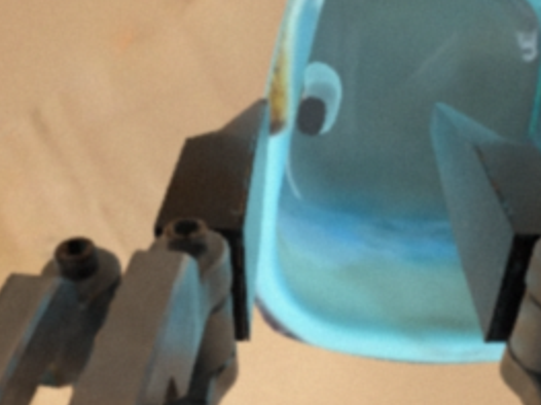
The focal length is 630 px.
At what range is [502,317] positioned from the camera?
0.282 feet

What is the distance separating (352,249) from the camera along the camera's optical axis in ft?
0.780

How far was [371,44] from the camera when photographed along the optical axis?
9.26 inches

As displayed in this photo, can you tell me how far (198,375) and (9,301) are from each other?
3.1 cm

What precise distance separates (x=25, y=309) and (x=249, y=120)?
0.218ft

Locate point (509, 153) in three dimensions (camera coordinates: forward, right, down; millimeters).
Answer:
(97, 39, -8)

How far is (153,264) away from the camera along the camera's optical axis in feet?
0.199

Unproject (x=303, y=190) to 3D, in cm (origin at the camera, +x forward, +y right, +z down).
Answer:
(24.9, 1.3, -0.5)

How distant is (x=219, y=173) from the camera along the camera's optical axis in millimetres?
92

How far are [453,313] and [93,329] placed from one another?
0.514 feet

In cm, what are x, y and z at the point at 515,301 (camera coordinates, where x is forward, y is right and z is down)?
(8.4, 3.5, 1.4)

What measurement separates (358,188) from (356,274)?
4.7 centimetres

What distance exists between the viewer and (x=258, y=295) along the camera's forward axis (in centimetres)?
16.9

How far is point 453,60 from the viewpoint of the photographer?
0.789ft

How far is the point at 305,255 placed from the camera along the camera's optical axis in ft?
0.707

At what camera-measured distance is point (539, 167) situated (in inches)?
3.67
